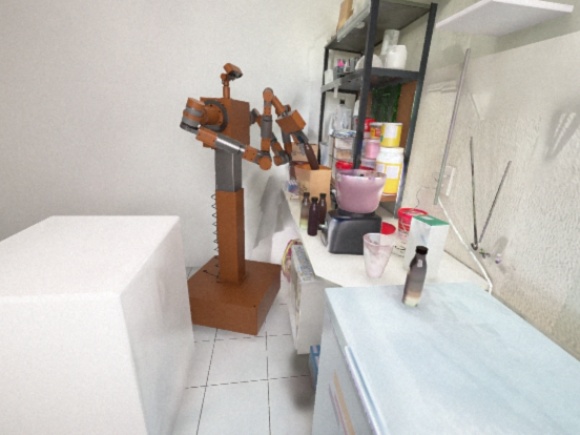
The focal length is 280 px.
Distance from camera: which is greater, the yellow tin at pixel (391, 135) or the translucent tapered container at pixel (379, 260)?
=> The yellow tin, by depth.
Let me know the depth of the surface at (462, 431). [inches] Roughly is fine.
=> It's 18 in away.
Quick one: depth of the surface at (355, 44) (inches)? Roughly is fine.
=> The depth is 75 in.
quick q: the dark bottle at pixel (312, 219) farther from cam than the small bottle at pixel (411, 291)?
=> Yes
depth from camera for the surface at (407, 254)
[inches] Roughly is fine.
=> It's roughly 39 in from the lens.
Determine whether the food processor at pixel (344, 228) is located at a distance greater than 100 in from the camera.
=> No
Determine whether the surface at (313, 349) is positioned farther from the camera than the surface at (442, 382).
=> Yes
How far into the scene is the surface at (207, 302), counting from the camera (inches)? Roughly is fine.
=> Maybe 68 in.
